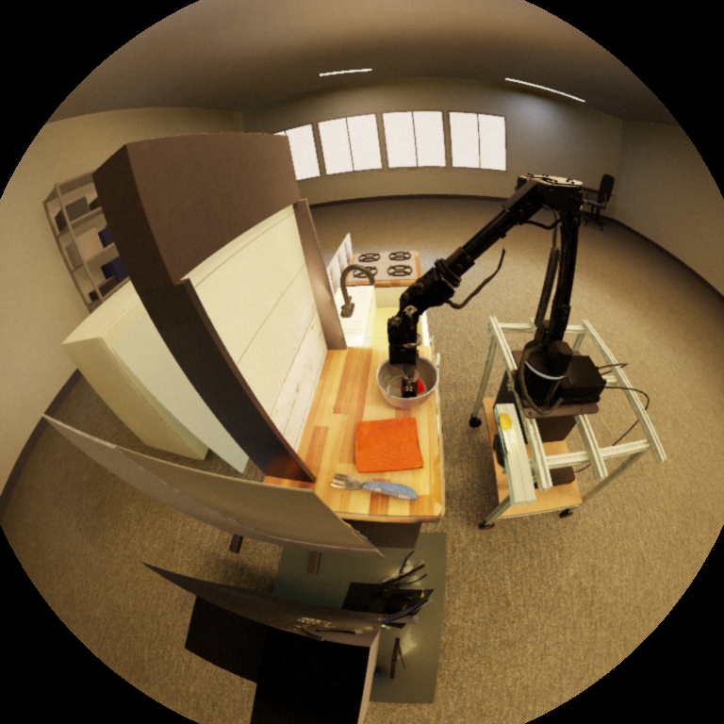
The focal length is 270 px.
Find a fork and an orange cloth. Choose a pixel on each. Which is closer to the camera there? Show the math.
Fork: at (404, 491), depth ~ 36.3 cm
Orange cloth: at (382, 456), depth ~ 42.0 cm
Compare the depths: 36.3 < 42.0
Closer: fork
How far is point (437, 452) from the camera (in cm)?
42.0
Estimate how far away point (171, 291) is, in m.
0.183
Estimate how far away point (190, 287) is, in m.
0.185
